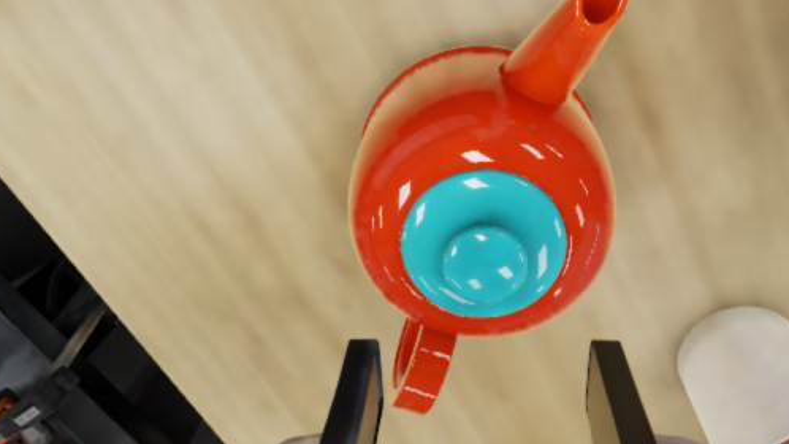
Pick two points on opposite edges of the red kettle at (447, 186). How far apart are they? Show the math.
Physical span ≈ 9.2 cm
Endpoints: (350, 181), (616, 196)
Span in the image = √((616 - 350)² + (196 - 181)²) = 266 px
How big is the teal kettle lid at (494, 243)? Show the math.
Physical span ≈ 5.6 cm
Endpoints: (400, 243), (567, 243)
Span in the image = 567 - 400 = 167 px
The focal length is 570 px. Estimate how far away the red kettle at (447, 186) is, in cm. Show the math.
Depth = focal length × physical span / span in the image = 570 × 9.2 / 266 = 19.7 cm
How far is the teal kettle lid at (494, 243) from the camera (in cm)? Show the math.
Depth = focal length × physical span / span in the image = 570 × 5.6 / 167 = 19.1 cm
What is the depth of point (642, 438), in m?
0.108
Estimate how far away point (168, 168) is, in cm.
27.5
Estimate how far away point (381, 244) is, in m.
0.195
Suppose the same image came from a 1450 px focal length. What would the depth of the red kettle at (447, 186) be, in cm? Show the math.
Depth = focal length × physical span / span in the image = 1450 × 9.2 / 266 = 50.2 cm
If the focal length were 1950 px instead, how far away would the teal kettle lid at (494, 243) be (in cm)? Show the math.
Depth = focal length × physical span / span in the image = 1950 × 5.6 / 167 = 65.4 cm
